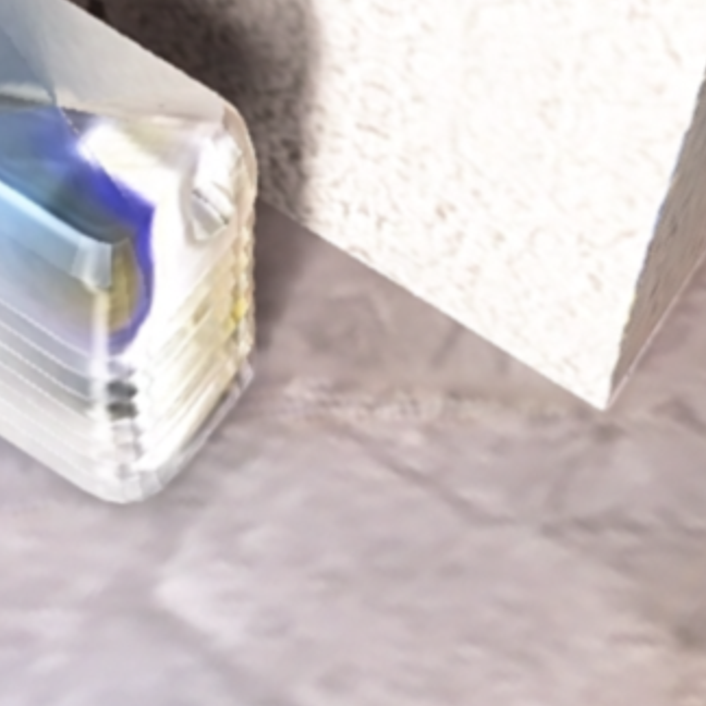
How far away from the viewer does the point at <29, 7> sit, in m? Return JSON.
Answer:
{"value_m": 1.44}
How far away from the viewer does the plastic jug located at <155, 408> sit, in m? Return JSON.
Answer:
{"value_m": 1.54}
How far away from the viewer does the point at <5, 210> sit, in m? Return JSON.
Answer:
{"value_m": 1.41}
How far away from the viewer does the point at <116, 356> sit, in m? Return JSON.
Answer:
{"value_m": 1.47}
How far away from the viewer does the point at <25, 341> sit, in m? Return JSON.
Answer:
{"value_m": 1.50}
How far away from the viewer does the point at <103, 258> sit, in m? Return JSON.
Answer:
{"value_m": 1.41}
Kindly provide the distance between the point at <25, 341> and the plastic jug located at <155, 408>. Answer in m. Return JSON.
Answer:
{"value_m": 0.07}
